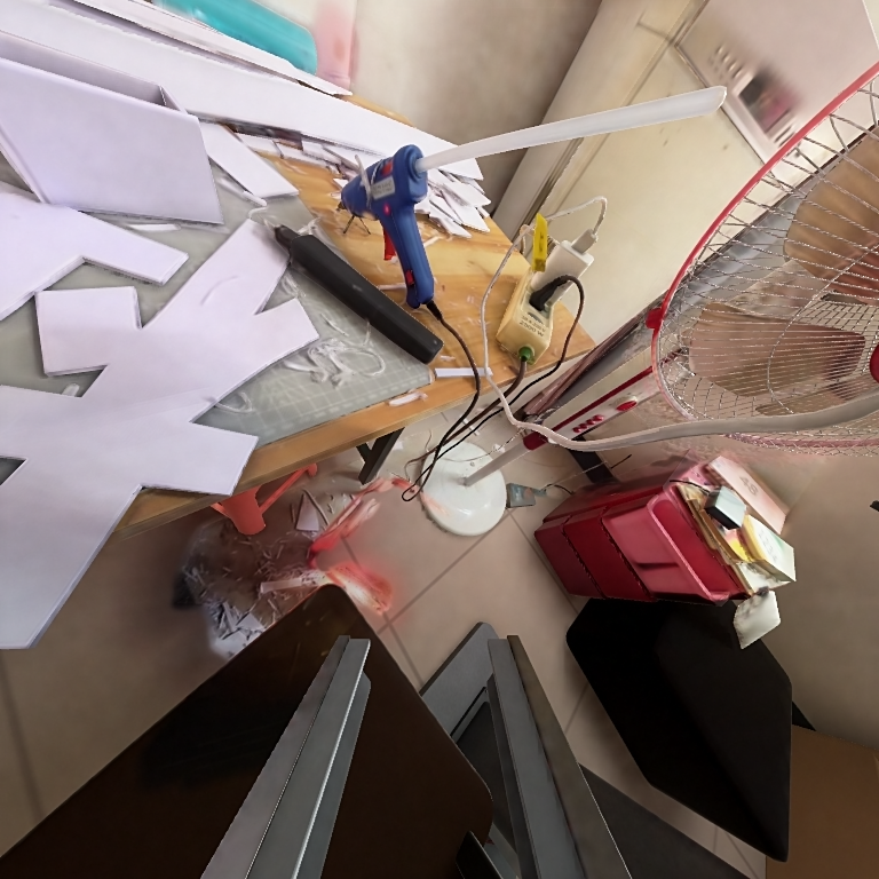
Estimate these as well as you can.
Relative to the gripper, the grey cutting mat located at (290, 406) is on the left.
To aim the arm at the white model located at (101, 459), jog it 0.146 metres to the left and 0.074 metres up.
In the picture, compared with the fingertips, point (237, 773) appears lower.
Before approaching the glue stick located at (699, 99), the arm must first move 0.107 metres to the right and 0.217 metres up.
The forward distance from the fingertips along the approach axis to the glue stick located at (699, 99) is 0.013 metres.
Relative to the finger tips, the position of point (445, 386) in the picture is higher.
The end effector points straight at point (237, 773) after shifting 0.212 metres to the left and 0.281 metres down.
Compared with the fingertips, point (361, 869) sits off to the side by 0.081 metres to the left.
